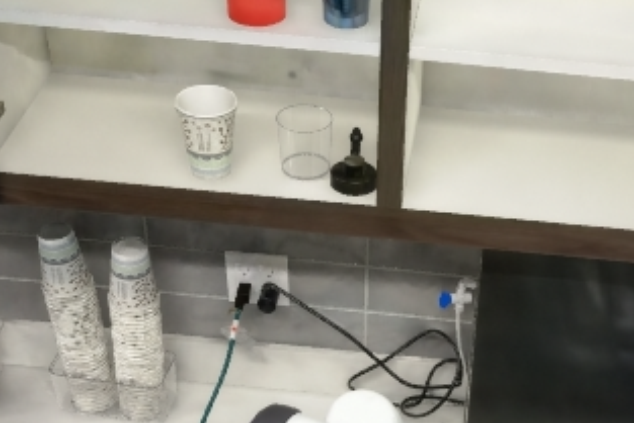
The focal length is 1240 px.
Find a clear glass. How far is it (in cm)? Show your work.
Pixel: (300, 128)
Endpoints: (303, 105), (303, 179)
Apparent size = 179 − 105 = 74 px
True size ≈ 11.3 cm
Depth = focal length × true size / apparent size = 1240 × 11.3 / 74 = 189.4 cm
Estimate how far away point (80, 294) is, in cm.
219.2
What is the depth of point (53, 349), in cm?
242.1
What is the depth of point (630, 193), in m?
1.869
